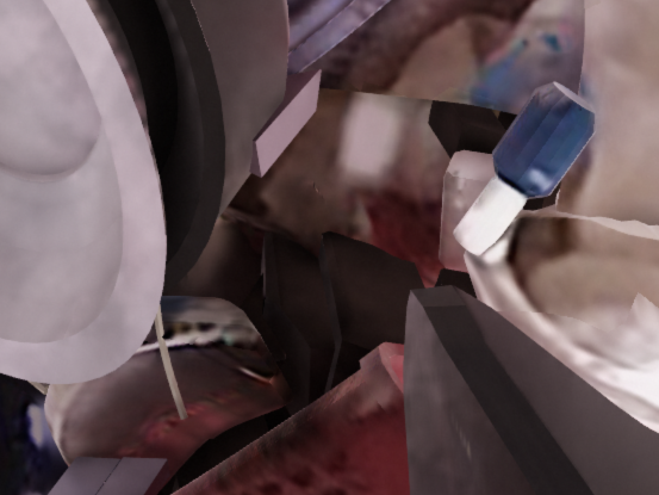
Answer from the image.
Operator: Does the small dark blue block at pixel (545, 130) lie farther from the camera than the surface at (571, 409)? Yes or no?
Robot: yes
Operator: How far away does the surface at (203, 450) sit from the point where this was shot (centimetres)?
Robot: The estimated depth of the surface at (203, 450) from the camera is 28.7 centimetres.
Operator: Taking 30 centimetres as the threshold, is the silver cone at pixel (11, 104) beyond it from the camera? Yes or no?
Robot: no
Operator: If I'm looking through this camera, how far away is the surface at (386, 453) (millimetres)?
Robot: Seen from the camera, the surface at (386, 453) lies at a depth of 173 millimetres.
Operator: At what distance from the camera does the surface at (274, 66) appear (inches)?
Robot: The surface at (274, 66) is at a depth of 6.6 inches.
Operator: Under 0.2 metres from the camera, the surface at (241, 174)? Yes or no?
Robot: yes
